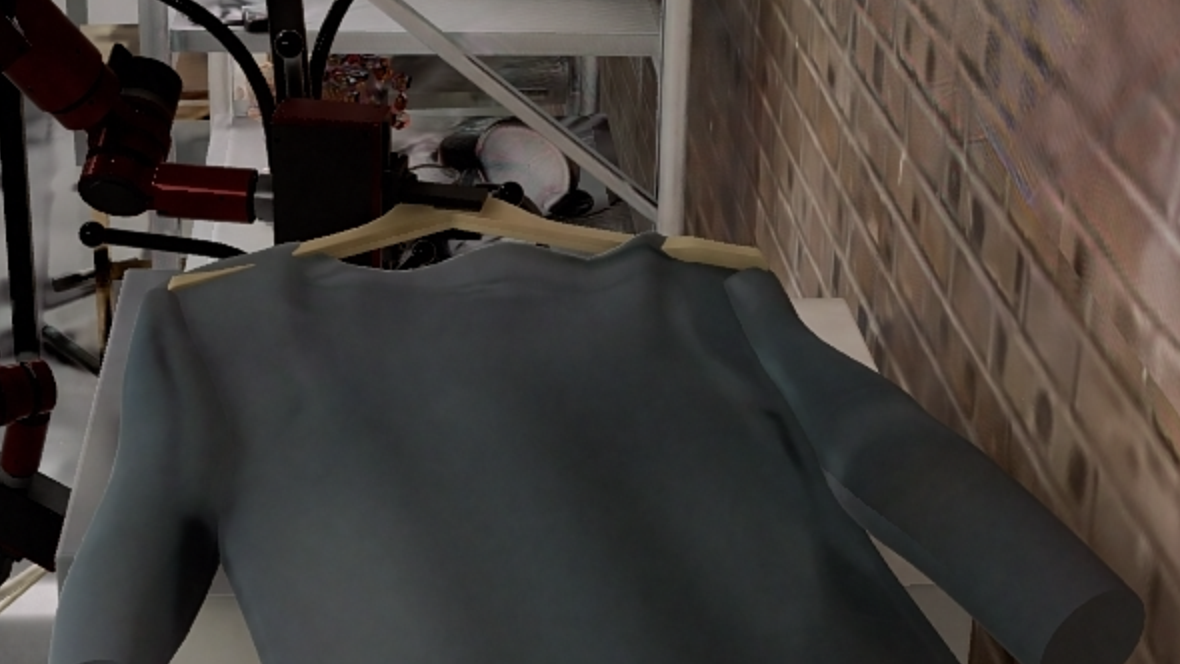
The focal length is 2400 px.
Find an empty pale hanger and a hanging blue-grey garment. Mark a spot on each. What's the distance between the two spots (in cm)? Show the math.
Empty pale hanger: at (27, 583), depth: about 280.4 cm
Hanging blue-grey garment: at (579, 469), depth: about 145.8 cm
Gap across the image: about 66.5 cm
Depth gap = 280.4 - 145.8 = 134.6 cm
Straight-line distance = sqrt(gap across the image^2 + depth gap^2) = sqrt(66.5^2 + 134.6^2) = 150.1 cm
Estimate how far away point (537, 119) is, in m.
2.674
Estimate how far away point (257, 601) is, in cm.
132.1
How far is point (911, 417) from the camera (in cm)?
142.6
